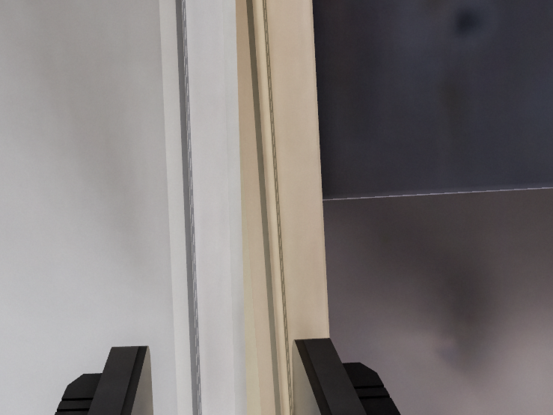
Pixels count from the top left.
Estimate, in the real 3D scene, the distance from point x=194, y=188 to point x=263, y=402.
Answer:
0.078 m.
Which one is deeper in the image, point x=167, y=234 or point x=217, y=190?
Answer:
Point x=167, y=234.
Which is the far one, point x=25, y=267 or point x=194, y=188?
Answer:
Point x=25, y=267.
From this vantage point, how far off is point x=326, y=340?
Answer:
0.153 m.
Please compute the straight-line distance between point x=217, y=190 and point x=326, y=340.
Answer:
0.034 m.
Guess how far point x=176, y=326 is from the lens.
Answer:
0.184 m.
Work out how far point x=263, y=402 is from the camera's viewpoint.
Answer:
0.207 m.
